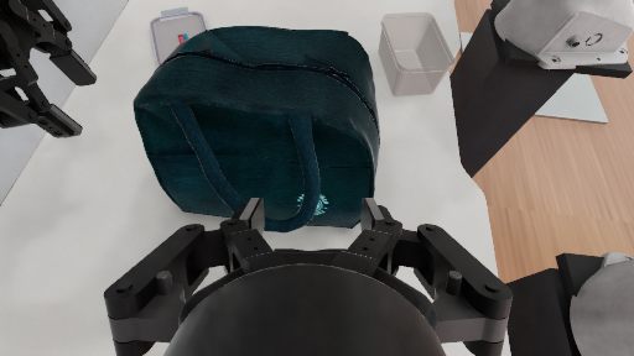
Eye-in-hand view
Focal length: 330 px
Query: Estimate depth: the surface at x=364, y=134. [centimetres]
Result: 28.8 centimetres
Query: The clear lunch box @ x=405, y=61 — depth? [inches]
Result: 21.4 inches
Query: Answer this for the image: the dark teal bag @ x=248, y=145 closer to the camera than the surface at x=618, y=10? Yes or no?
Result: Yes
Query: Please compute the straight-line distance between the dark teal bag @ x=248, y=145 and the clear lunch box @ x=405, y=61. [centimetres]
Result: 36.8 centimetres
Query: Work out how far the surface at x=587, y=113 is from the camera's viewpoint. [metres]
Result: 1.433 metres
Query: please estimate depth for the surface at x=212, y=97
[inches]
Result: 10.1 inches
